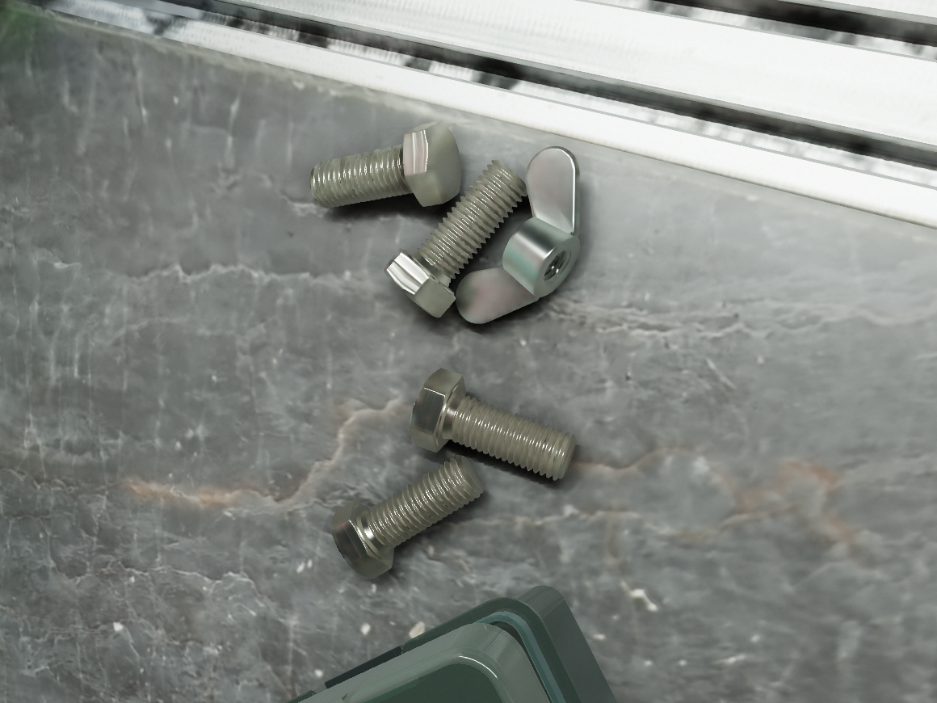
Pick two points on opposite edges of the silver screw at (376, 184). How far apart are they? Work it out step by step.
Actual span: about 4.8 cm
Edges: (320, 205), (459, 154)
Apparent span = sqrt((459 - 320)^2 + (205 - 154)^2) = 148 px
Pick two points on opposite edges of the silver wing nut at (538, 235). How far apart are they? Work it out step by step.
Actual span: about 5.0 cm
Edges: (489, 321), (579, 166)
Apparent span = sqrt((579 - 489)^2 + (321 - 166)^2) = 179 px
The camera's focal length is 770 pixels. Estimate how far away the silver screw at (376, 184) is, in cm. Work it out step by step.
Distance from the camera = focal length * actual span / apparent span = 770 * 4.8 / 148 = 25.0 cm
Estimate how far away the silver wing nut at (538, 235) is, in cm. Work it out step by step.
Distance from the camera = focal length * actual span / apparent span = 770 * 5.0 / 179 = 21.5 cm
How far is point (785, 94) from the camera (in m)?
0.211
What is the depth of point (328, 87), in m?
0.266
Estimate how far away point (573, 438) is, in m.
0.222
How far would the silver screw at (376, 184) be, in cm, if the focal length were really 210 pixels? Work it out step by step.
Distance from the camera = focal length * actual span / apparent span = 210 * 4.8 / 148 = 6.8 cm
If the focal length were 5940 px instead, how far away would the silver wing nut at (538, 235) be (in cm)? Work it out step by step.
Distance from the camera = focal length * actual span / apparent span = 5940 * 5.0 / 179 = 165.9 cm
